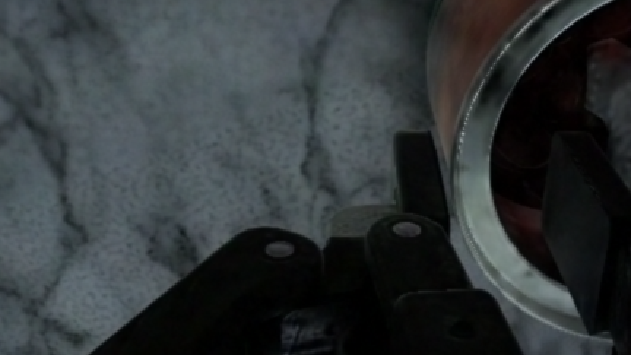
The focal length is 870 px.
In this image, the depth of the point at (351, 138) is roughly 24 centimetres.
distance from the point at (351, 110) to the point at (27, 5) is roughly 9 centimetres
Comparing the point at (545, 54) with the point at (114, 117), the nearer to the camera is the point at (545, 54).
